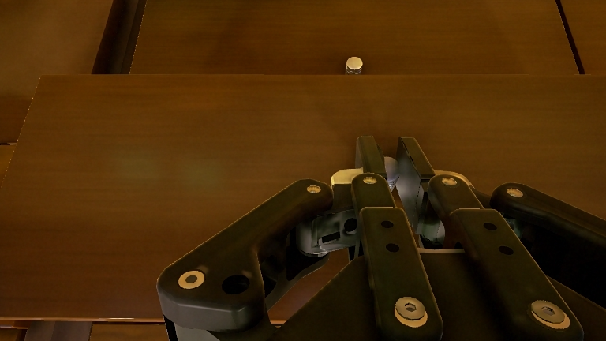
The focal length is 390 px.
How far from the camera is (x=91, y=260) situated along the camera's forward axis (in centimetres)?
16.6

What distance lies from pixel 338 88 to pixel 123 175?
0.112 meters

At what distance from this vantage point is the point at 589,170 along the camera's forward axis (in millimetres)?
179

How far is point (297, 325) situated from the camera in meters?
0.076

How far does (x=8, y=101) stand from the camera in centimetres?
29.5

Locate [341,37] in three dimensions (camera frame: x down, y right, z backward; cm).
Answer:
(-10.8, 3.1, -31.7)

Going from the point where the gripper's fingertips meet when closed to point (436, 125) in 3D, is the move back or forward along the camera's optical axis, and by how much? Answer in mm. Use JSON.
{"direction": "forward", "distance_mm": 21}

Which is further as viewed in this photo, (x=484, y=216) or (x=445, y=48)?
(x=445, y=48)

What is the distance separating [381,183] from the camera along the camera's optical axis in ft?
0.401

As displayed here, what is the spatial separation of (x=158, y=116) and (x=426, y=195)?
0.135m

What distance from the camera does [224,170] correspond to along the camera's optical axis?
18.2cm

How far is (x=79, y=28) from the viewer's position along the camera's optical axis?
325 millimetres

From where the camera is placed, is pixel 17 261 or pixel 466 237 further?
pixel 17 261

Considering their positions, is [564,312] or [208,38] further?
[208,38]

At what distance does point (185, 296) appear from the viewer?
80 millimetres

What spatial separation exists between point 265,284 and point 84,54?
0.947 ft

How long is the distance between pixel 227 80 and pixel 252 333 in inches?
5.85

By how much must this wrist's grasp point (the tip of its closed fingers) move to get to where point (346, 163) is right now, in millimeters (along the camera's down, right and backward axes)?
(2, -15, -13)

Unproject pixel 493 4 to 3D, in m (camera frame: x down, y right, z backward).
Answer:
(-0.139, 0.160, -0.328)

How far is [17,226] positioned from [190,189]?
0.076 metres

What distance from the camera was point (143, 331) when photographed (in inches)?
9.43

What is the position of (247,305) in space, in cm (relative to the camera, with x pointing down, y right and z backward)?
(2.7, -1.1, -8.0)

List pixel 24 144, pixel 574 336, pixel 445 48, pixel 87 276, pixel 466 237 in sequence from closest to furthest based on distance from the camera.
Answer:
pixel 574 336 < pixel 466 237 < pixel 87 276 < pixel 24 144 < pixel 445 48

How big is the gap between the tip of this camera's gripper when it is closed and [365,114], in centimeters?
3.2

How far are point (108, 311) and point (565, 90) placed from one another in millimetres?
235

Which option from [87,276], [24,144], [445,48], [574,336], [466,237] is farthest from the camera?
[445,48]

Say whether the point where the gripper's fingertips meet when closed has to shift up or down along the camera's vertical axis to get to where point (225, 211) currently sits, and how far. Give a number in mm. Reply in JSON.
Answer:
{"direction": "down", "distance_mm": 24}
